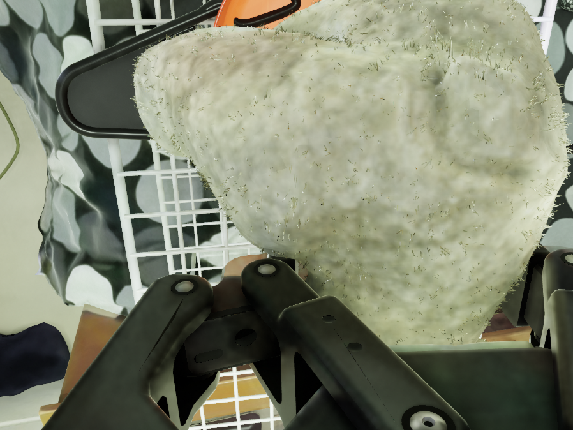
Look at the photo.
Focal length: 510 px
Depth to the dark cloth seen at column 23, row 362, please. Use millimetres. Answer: 1653 mm.
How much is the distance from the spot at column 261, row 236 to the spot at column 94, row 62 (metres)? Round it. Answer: 0.19 m.
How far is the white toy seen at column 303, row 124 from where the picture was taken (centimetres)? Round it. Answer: 10 cm.
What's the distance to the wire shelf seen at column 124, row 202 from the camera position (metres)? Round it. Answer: 0.30 m.
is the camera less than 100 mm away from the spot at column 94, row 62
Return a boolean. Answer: False
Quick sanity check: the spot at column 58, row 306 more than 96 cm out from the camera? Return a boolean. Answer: True
